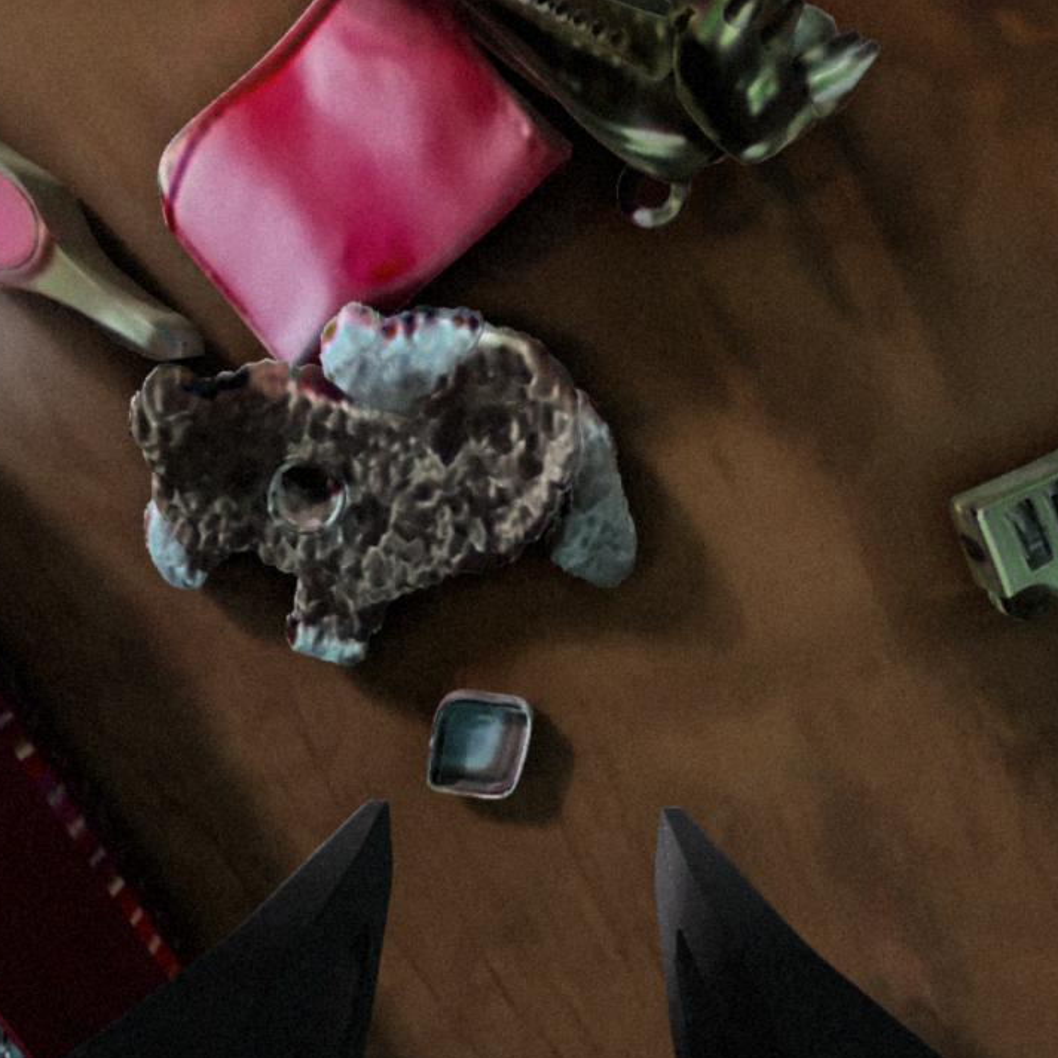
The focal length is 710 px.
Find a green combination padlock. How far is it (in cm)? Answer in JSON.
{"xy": [1033, 535], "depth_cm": 10.6}
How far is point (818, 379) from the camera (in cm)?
11.3
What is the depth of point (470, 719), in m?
0.13
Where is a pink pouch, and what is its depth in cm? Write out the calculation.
Location: (364, 106)
Endpoints: (205, 274), (478, 44)
Size in pixels = √((478 - 205)² + (274 - 44)²) = 357 px
Physical size ≈ 5.1 cm
Depth = focal length · physical size / size in pixels = 710 · 5.1 / 357 = 10.1 cm
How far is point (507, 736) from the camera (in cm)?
12.8
